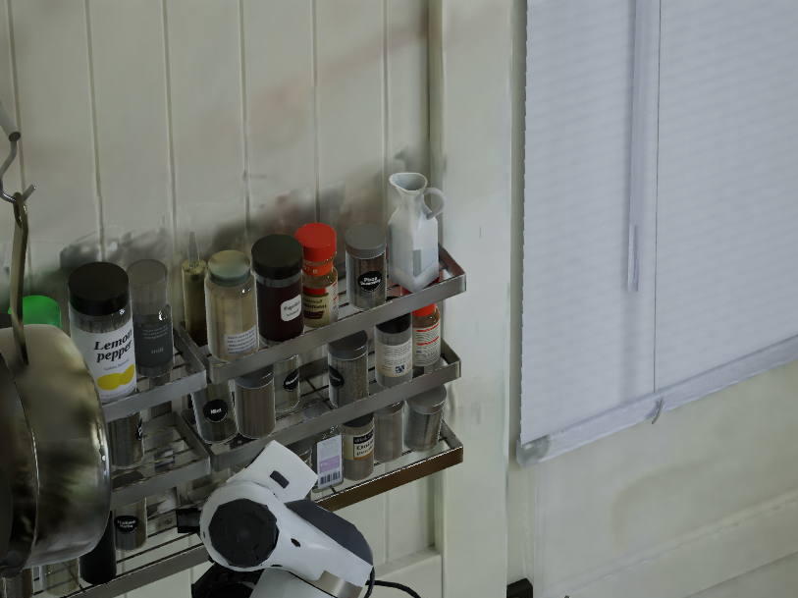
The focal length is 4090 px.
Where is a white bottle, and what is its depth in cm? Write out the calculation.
Pixel: (414, 253)
Opposite edges: (387, 232), (437, 233)
Apparent span = √((437 − 387)² + (233 − 232)²) = 50 px
Physical span ≈ 5.4 cm
Depth = focal length × physical span / apparent span = 4090 × 5.4 / 50 = 441.7 cm
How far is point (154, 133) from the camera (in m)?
4.206
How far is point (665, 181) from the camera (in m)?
4.791
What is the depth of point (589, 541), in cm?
515.0
